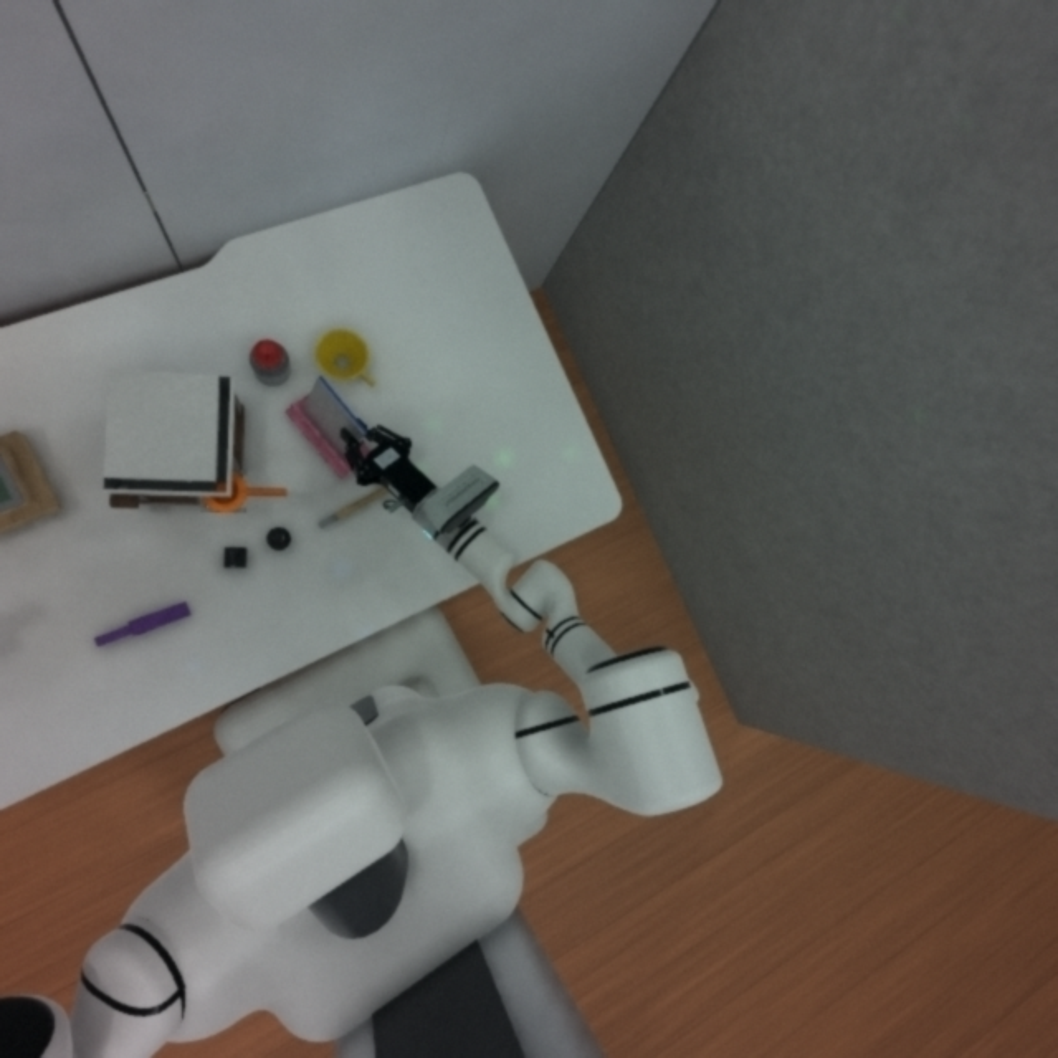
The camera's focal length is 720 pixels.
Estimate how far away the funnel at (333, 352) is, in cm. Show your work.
True size ≈ 7.2 cm
Opposite edges: (315, 349), (368, 359)
Apparent size = sqrt((368 - 315)^2 + (359 - 349)^2) = 54 px
Distance = focal length * true size / apparent size = 720 * 7.2 / 54 = 96.0 cm
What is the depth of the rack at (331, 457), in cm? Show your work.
True size ≈ 12.7 cm
Opposite edges: (296, 401), (341, 479)
Apparent size = sqrt((341 - 296)^2 + (479 - 401)^2) = 90 px
Distance = focal length * true size / apparent size = 720 * 12.7 / 90 = 101.6 cm
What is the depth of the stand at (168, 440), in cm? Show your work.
True size ≈ 18.0 cm
Opposite edges: (105, 438), (244, 444)
Apparent size = sqrt((244 - 105)^2 + (444 - 438)^2) = 139 px
Distance = focal length * true size / apparent size = 720 * 18.0 / 139 = 93.2 cm
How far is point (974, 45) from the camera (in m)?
0.759
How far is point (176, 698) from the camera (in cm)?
95.8
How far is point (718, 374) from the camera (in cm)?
139.8
